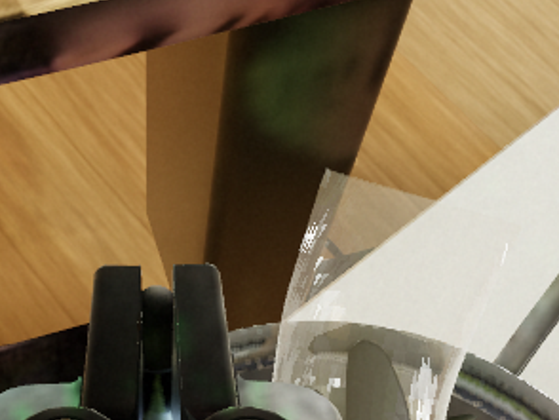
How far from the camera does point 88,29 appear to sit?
0.48 m

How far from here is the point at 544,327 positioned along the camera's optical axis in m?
0.27

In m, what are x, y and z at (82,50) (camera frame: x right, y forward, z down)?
(-0.095, 0.488, -0.077)

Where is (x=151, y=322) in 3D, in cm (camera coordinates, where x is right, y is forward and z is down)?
(-1.8, 14.3, 1.6)

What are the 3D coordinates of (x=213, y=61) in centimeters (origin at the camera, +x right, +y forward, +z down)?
(-3.8, 59.4, -8.5)

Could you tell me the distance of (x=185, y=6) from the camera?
19.17 inches

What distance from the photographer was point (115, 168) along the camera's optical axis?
1.21m

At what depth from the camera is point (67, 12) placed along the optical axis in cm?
46.0

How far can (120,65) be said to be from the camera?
1.28 metres

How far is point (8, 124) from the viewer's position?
1221 mm

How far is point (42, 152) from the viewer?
120.8cm

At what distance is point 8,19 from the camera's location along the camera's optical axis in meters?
0.43
